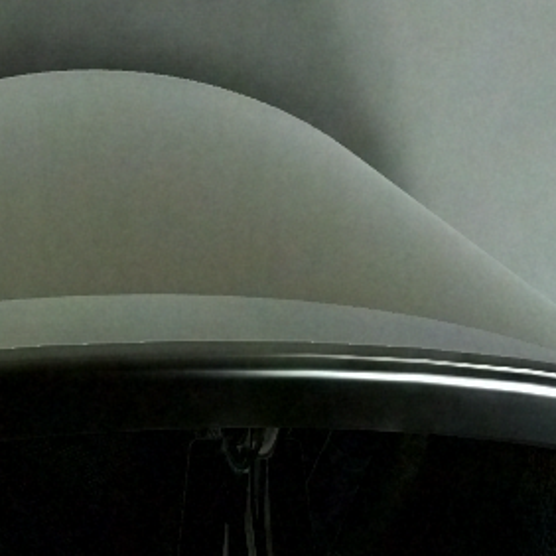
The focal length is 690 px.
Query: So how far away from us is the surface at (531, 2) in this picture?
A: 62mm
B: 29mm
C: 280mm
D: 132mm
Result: D
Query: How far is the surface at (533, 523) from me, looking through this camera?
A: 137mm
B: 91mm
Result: A
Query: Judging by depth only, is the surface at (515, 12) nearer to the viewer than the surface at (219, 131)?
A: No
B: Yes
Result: A
